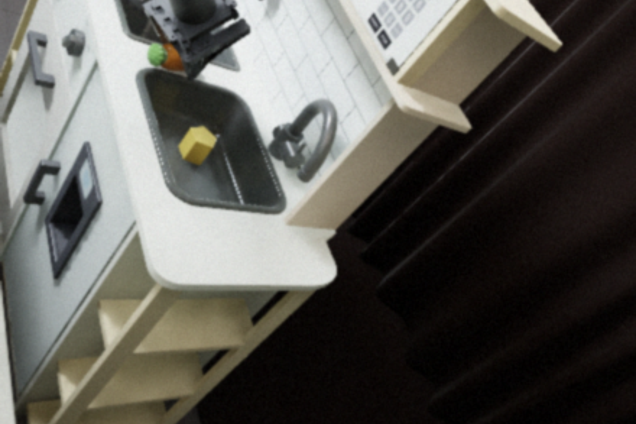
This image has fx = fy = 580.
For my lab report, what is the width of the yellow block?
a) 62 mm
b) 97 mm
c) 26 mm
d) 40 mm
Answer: d)
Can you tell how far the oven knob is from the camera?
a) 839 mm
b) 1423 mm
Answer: a)
